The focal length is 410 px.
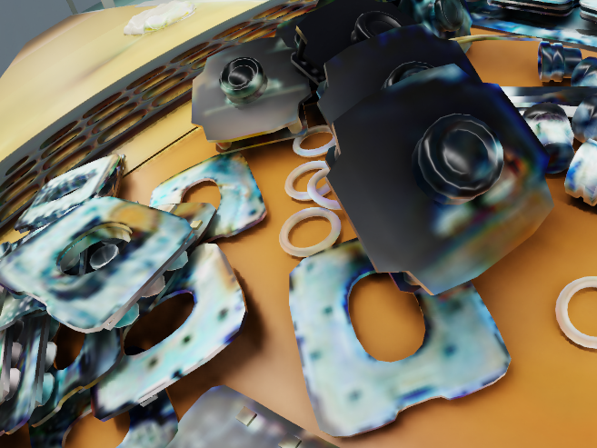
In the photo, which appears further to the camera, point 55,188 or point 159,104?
point 159,104

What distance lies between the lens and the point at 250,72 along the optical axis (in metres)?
0.141

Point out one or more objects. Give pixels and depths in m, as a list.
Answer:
- pale blue square plate (346, 385): 0.080 m

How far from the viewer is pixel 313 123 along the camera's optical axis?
0.539 feet

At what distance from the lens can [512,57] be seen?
0.157m

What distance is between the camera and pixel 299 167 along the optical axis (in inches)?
5.49

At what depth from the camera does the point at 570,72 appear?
0.125 meters

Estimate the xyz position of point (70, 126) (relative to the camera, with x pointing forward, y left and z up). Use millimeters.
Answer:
(264, 171, 67)

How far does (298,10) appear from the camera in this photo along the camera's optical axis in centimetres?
28.4

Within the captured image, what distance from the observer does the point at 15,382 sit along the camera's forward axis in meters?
0.090

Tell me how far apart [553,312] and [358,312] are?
4.6 centimetres

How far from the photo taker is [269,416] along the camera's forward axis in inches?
3.22

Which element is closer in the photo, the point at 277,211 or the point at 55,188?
the point at 277,211

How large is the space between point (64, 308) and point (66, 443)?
0.045 m

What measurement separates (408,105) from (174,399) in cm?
8.9

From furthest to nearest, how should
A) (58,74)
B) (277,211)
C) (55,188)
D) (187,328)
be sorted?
(58,74) > (55,188) > (277,211) > (187,328)

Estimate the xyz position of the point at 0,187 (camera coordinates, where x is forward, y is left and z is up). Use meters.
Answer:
(0.228, 0.205, 0.019)

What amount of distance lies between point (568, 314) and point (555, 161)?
47 millimetres
